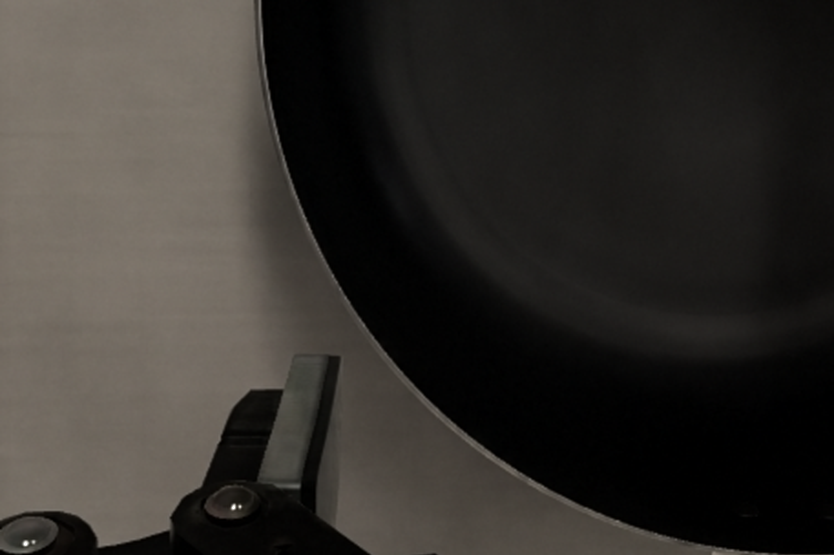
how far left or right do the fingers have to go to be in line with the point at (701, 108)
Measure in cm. right 5 centimetres
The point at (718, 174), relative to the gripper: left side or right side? right
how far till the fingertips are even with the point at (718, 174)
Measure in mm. 169 millimetres
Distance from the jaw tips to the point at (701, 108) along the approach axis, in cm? 17 centimetres
